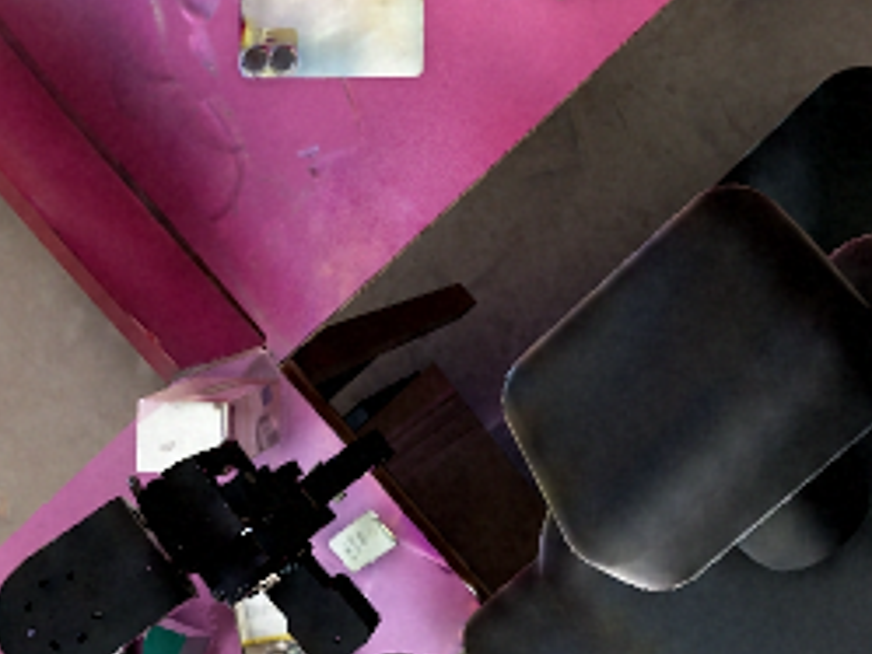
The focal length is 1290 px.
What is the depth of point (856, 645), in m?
0.576
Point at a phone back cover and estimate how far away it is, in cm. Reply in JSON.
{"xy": [295, 15], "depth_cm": 112.2}
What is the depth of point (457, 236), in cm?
188.0
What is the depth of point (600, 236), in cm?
185.1
